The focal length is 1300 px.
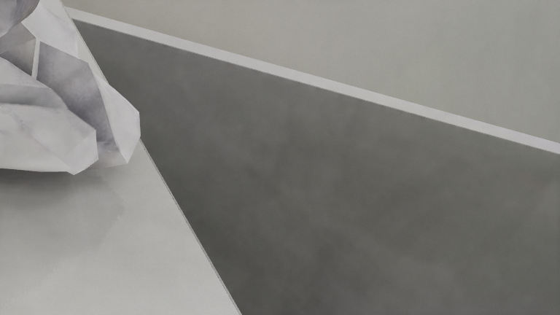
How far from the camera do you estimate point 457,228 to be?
2.198 feet

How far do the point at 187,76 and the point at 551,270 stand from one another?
0.701ft

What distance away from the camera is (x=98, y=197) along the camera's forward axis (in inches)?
13.81

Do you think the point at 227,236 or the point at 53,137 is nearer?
the point at 53,137

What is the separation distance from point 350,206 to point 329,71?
17.2 cm

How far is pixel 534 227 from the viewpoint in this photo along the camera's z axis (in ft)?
2.164

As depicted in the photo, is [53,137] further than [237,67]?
No

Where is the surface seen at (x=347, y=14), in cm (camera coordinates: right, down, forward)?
(4.3, -9.0, 82.1)

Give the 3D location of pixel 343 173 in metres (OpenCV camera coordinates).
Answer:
(0.033, 0.008, 0.677)

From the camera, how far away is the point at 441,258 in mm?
677

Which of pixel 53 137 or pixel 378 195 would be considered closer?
pixel 53 137

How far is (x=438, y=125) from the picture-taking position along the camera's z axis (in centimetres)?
65.7

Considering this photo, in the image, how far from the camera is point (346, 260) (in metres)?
0.690

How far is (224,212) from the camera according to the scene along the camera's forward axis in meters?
0.700

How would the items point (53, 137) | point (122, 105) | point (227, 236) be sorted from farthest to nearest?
point (227, 236) → point (122, 105) → point (53, 137)

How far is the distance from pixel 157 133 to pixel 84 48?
0.222 meters

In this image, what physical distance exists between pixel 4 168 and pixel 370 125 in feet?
1.126

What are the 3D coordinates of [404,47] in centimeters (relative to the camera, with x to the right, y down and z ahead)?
(8.0, -7.2, 84.2)

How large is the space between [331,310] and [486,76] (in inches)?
9.62

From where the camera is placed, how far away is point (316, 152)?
0.677 metres

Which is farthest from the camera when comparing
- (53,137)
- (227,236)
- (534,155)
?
(227,236)

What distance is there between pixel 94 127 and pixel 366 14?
49.9cm

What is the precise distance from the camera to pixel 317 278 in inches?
27.45
